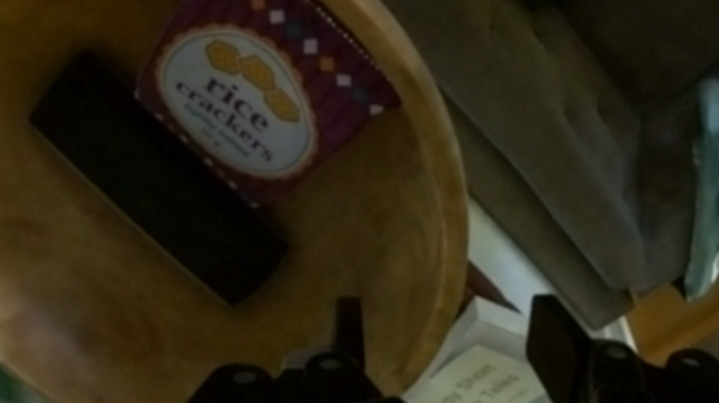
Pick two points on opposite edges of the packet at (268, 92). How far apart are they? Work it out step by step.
Physical size ≈ 8.2 cm
Edge pixels: (178, 8), (335, 155)
Size in the image = √((335 - 178)² + (155 - 8)²) = 215 px
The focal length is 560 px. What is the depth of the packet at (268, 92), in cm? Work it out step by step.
Depth = focal length × physical size / size in the image = 560 × 8.2 / 215 = 21.4 cm
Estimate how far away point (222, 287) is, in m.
0.31
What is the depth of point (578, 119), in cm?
71.3
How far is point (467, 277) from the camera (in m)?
0.37
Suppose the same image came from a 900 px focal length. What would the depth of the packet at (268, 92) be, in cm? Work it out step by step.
Depth = focal length × physical size / size in the image = 900 × 8.2 / 215 = 34.3 cm
